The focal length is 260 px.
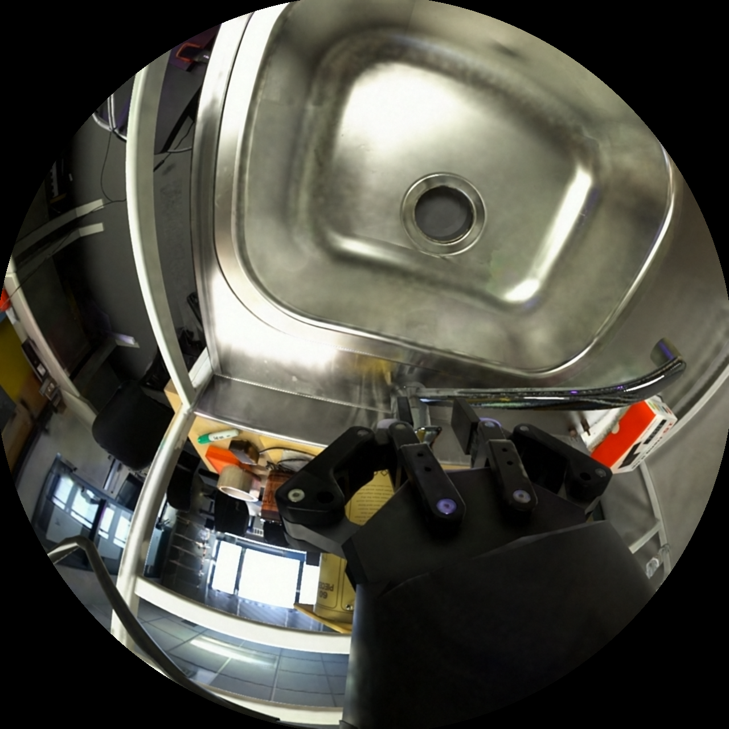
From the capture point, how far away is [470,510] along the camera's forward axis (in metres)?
0.067

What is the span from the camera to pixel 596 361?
0.812ft

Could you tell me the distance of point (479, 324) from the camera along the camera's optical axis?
1.033ft

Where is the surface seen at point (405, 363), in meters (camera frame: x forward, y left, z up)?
(0.271, -0.044, 0.001)

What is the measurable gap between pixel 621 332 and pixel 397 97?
0.402 m

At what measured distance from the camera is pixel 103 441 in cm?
61.8

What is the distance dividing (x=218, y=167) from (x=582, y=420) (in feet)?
2.013

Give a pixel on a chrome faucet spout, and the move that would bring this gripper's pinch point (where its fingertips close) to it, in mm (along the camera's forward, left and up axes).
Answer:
(602, 400), offset (-39, -127, 5)

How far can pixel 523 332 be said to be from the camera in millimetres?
318

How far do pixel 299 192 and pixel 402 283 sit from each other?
0.181 metres

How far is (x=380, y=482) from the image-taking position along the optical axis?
373mm

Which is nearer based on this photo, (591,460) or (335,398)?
(591,460)

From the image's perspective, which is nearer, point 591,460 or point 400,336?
point 591,460

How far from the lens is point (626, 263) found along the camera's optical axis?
6.67 inches

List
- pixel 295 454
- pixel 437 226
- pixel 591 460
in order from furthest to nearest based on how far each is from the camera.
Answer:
pixel 295 454
pixel 437 226
pixel 591 460

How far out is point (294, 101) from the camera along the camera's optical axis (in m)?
0.143

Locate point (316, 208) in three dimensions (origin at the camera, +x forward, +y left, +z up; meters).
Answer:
(0.286, 0.062, 0.204)

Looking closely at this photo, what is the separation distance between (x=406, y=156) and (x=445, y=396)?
28.7cm

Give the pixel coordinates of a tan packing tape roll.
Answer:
(239, 480)
